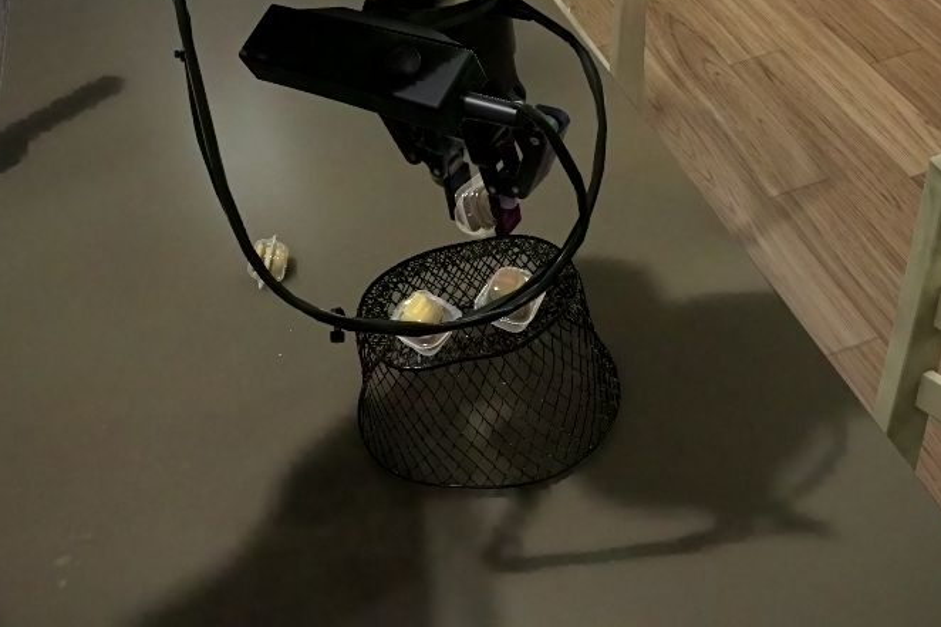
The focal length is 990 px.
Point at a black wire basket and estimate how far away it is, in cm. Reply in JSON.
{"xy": [574, 273], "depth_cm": 66.6}
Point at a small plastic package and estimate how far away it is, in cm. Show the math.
Pixel: (476, 219)
Opposite edges: (464, 183), (481, 240)
Size in the image = √((481 − 464)² + (240 − 183)²) = 59 px
Real size ≈ 3.9 cm
Depth = focal length × real size / size in the image = 990 × 3.9 / 59 = 65.4 cm
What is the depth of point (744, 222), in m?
2.16
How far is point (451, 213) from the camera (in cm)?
66.2
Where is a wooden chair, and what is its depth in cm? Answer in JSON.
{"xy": [934, 317], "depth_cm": 87.6}
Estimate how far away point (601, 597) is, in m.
0.62
